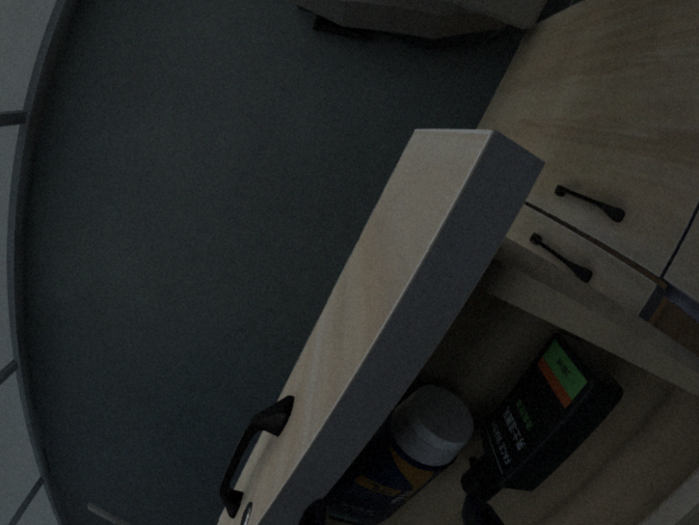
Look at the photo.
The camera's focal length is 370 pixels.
* **the dark pump bottle at (549,421) distance from the door at (624,126):** 14.3 inches
* **real distance the spot at pixel (273,357) to the spot at pixel (490,60):** 47.0 inches
* **depth to the dark pump bottle at (549,421):** 7.7 inches
* **deeper of the spot at pixel (273,357) and the door at (624,126):** The spot at pixel (273,357)
* **measured depth of the spot at pixel (164,447):** 59.1 inches
* **camera-to-spot at pixel (556,76) distance:** 22.0 inches
